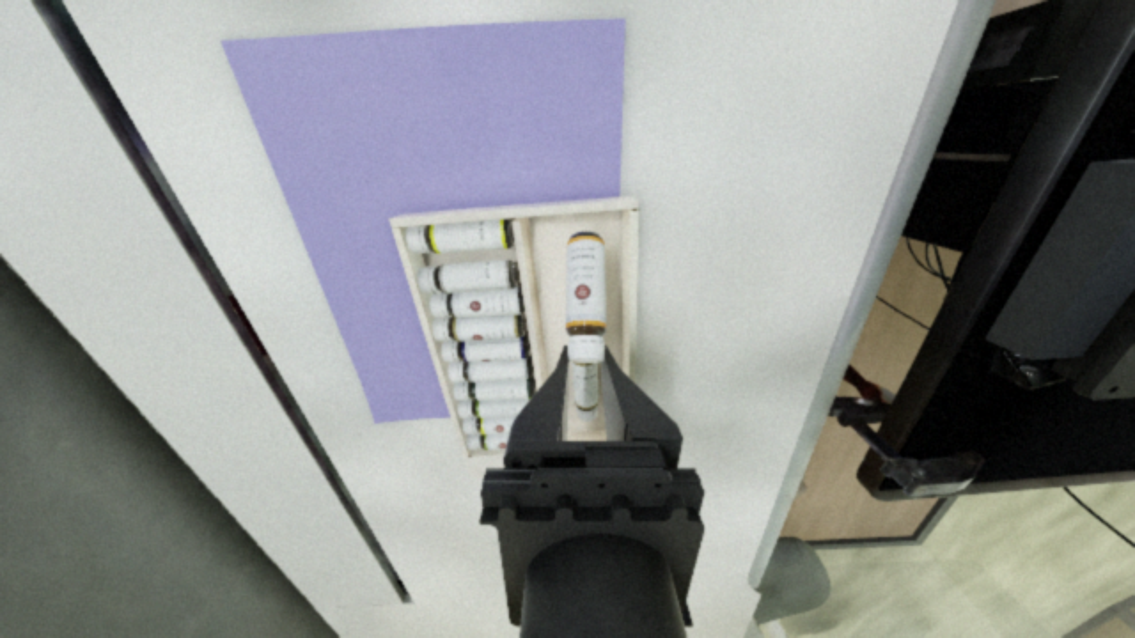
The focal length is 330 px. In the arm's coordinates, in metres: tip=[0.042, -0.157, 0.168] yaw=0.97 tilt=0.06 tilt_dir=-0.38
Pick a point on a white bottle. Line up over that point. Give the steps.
White bottle: pixel (582, 396)
Spot straight below the gripper: (579, 291)
Offset right in the image ≈ 0.003 m
Offset up in the image ≈ -0.100 m
Image right, in the arm's axes = (cos(yaw), sin(yaw)) = (cos(0.97), sin(0.97)) = (0.565, 0.825)
Image up, in the arm's axes = (-sin(yaw), cos(yaw)) = (-0.825, 0.565)
Move = offset right × image right + offset up × image up = 0.003 × (0.565, 0.825) + (-0.100) × (-0.825, 0.565) = (0.084, -0.054) m
New position = tip + move = (0.042, -0.157) + (0.084, -0.054) = (0.126, -0.211) m
Length of the move = √(0.084² + (-0.054)²) = 0.100 m
Lined up before the move (within 0.02 m)? 0.100 ≥ 0.02, so no
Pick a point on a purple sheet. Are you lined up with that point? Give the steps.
Purple sheet: pixel (552, 101)
Spot straight below the gripper: (579, 291)
Offset right in the image ≈ -0.020 m
Offset up in the image ≈ 0.141 m
Image right, in the arm's axes = (cos(yaw), sin(yaw)) = (cos(0.97), sin(0.97)) = (0.565, 0.825)
Image up, in the arm's axes = (-sin(yaw), cos(yaw)) = (-0.825, 0.565)
Move = offset right × image right + offset up × image up = -0.020 × (0.565, 0.825) + 0.141 × (-0.825, 0.565) = (-0.128, 0.063) m
New position = tip + move = (0.042, -0.157) + (-0.128, 0.063) = (-0.086, -0.094) m
Length of the move = √((-0.128)² + 0.063²) = 0.143 m
Lined up (within 0.02 m)? 0.143 ≥ 0.02, so no
